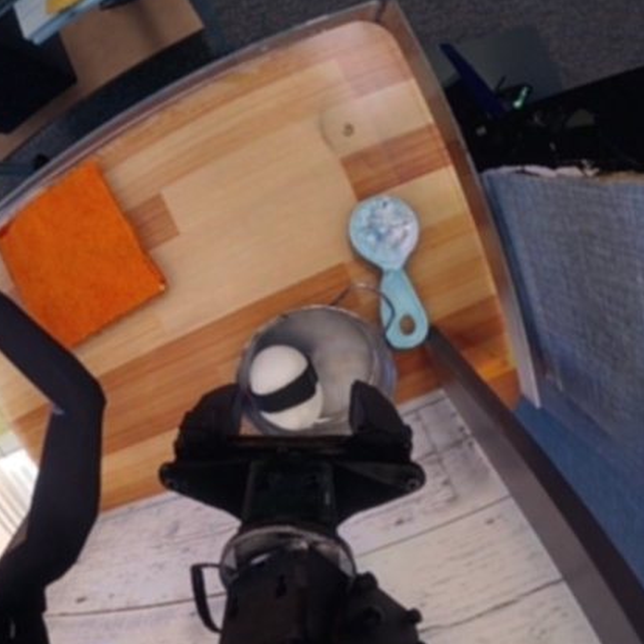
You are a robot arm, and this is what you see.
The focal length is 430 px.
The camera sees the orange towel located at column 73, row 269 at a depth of 24cm.
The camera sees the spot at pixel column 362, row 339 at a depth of 27cm.
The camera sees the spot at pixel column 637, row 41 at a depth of 66cm.
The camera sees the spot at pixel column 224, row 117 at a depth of 23cm.
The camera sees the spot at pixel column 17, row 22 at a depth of 35cm.
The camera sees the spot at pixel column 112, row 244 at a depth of 24cm.
